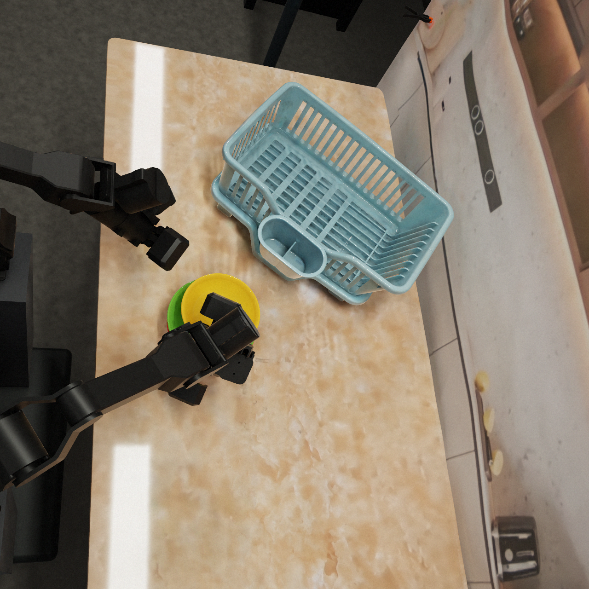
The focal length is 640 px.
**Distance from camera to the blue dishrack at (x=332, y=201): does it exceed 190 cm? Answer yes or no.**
No

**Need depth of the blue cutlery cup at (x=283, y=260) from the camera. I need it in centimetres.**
121 cm

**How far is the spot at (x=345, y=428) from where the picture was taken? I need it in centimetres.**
127 cm

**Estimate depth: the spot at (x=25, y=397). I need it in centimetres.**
73 cm

